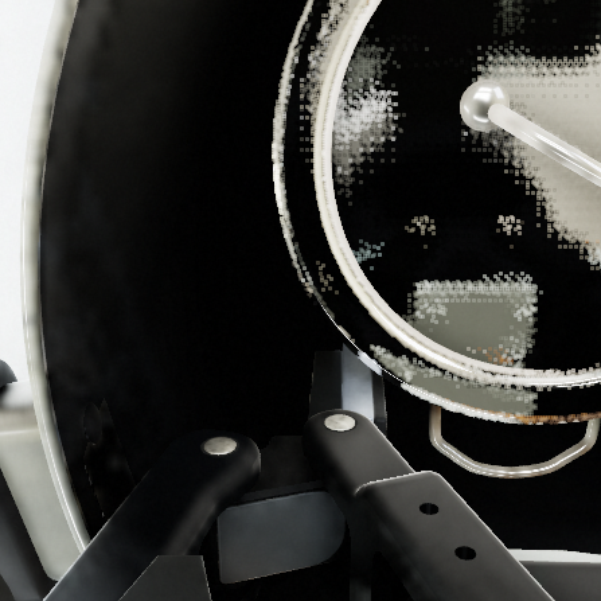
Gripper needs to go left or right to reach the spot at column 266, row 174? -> Left
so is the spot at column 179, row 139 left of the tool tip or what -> Yes
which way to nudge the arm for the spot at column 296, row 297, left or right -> Left
